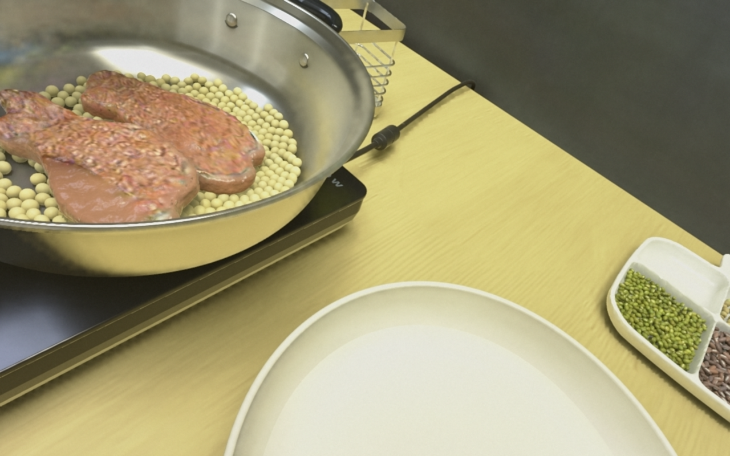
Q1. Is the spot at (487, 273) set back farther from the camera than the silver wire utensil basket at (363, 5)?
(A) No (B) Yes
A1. (A)

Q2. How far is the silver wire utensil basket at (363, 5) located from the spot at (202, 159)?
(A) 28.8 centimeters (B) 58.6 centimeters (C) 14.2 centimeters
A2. (A)

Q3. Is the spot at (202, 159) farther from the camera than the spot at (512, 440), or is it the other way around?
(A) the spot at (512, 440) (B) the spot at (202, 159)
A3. (B)

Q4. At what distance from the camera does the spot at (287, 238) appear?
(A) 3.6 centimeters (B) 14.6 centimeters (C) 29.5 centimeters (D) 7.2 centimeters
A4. (C)

